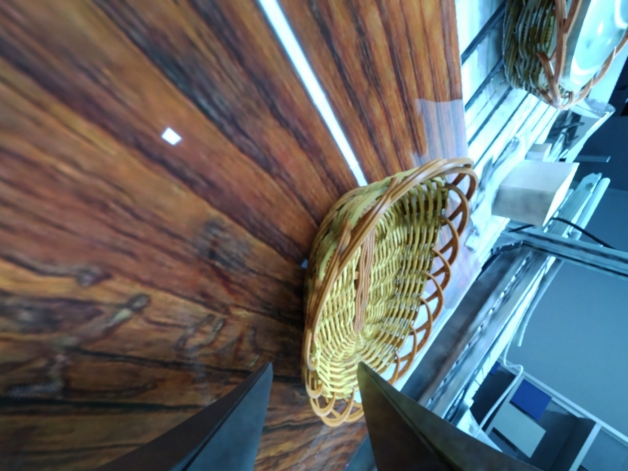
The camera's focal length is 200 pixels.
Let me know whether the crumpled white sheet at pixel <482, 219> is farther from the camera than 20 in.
no
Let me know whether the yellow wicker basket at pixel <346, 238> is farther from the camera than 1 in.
yes
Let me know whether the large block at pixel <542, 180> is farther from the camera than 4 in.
yes
